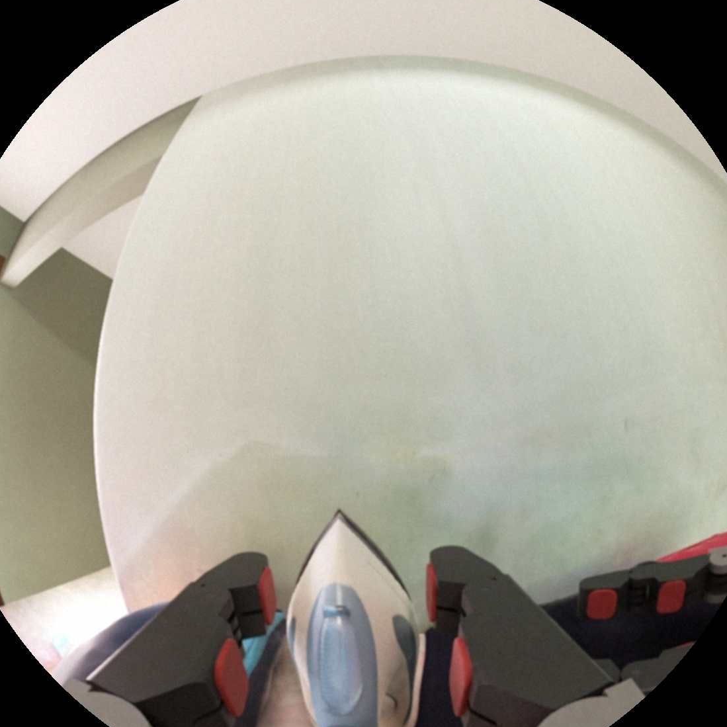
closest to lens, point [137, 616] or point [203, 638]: point [203, 638]
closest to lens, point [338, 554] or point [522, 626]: point [522, 626]
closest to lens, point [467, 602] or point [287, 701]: point [467, 602]
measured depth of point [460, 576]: 117 millimetres
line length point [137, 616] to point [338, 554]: 350 millimetres
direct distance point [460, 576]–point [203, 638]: 125 millimetres
